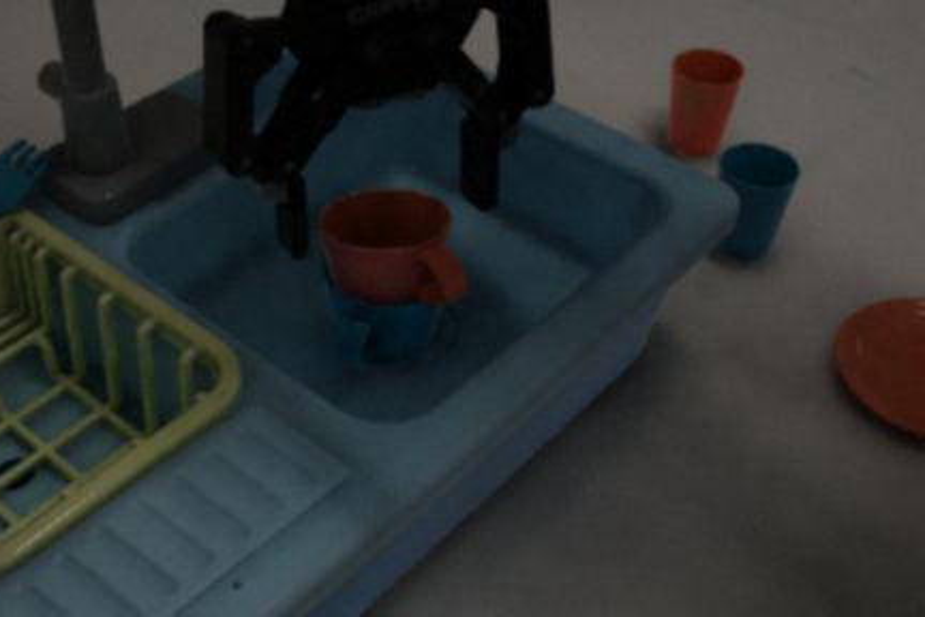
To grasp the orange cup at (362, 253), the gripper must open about 5.3 cm.
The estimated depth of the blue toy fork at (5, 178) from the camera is 55.8 cm.
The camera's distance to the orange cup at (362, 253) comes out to 53.9 cm.
